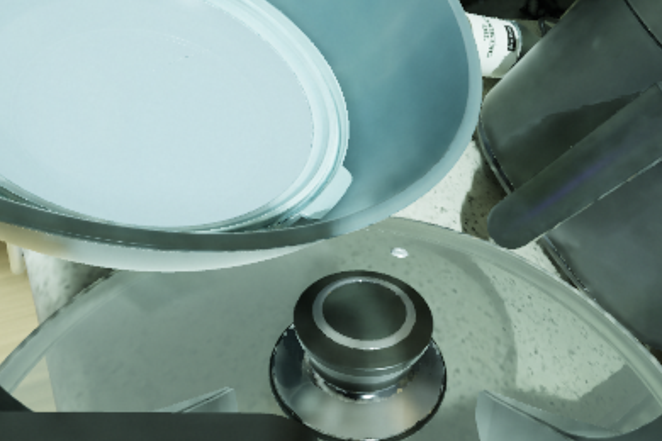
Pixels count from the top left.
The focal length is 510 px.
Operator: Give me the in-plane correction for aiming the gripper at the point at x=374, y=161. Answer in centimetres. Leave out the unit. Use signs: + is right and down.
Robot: (+0.7, -1.3)
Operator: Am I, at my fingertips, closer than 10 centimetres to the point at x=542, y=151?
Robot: no
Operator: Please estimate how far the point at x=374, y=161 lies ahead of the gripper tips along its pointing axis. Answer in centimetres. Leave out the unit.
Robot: 14.7
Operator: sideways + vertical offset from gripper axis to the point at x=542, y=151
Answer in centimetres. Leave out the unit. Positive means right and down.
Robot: (+13.1, +1.9)
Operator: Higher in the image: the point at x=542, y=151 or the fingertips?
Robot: the point at x=542, y=151
